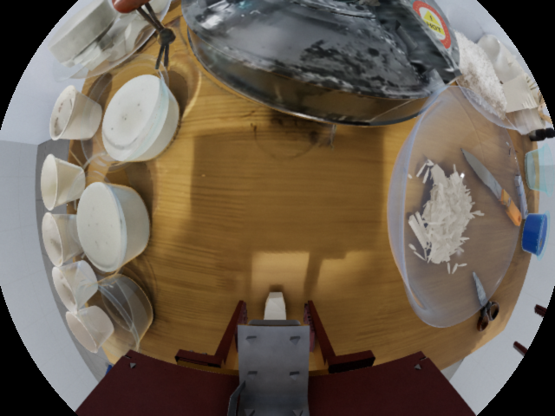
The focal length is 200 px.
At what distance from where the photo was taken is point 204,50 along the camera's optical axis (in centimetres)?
9.7

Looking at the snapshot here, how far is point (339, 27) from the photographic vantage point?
0.083 meters

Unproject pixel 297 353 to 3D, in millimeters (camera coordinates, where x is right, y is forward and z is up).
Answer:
(7, 61, -55)

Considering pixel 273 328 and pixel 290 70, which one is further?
pixel 290 70

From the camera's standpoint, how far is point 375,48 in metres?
0.084

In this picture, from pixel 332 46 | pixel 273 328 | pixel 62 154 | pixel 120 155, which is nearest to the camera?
pixel 273 328

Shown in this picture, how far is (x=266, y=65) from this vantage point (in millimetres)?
84

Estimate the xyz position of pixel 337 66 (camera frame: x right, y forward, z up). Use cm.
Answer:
(3.3, 8.6, 7.8)

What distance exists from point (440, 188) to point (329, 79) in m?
0.144

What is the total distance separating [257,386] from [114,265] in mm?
157

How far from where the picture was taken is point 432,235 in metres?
0.152

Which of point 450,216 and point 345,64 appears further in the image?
point 450,216

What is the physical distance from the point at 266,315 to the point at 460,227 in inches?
8.45

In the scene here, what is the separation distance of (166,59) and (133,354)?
0.176 meters

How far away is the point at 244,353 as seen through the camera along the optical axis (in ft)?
0.199

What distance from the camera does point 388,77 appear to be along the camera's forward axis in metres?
0.087

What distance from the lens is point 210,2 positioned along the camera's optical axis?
7.7 cm

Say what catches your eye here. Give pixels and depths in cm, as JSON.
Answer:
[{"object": "tub", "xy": [124, 106], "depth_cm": 12.7}]
